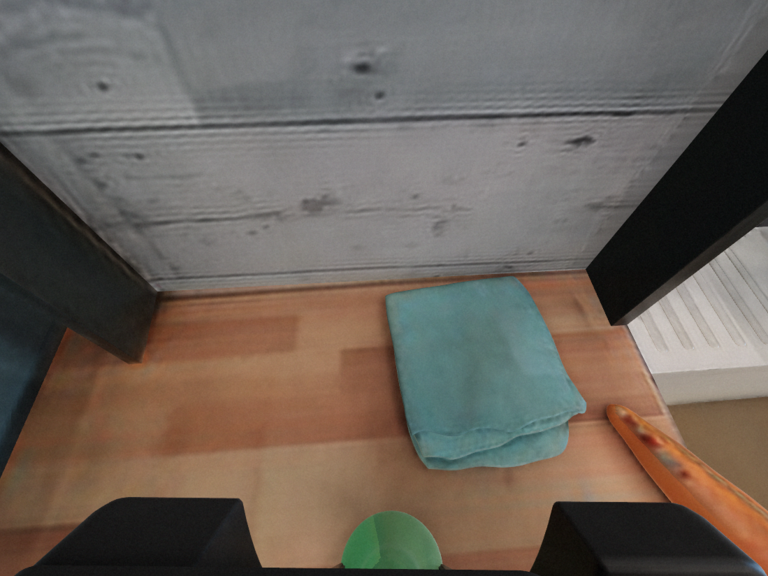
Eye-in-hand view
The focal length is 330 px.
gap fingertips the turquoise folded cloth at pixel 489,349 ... 13 cm
